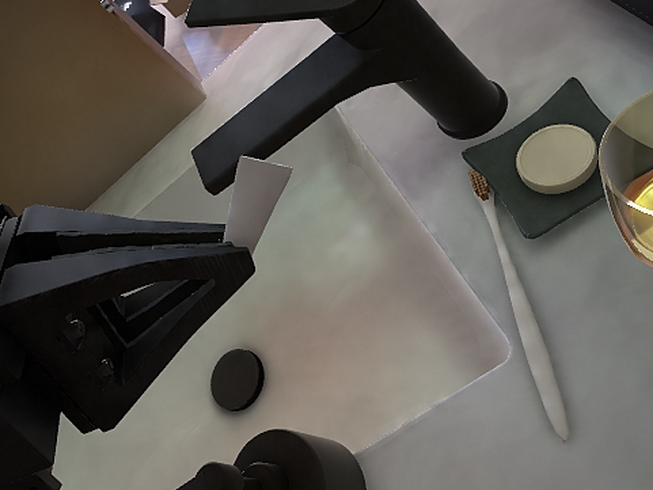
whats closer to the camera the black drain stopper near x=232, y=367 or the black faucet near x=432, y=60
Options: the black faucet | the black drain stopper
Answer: the black faucet
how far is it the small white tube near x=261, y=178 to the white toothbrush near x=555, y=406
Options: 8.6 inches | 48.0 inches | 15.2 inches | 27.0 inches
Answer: 8.6 inches
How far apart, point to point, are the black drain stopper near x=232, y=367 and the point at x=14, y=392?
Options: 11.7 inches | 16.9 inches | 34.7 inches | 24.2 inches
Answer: 16.9 inches
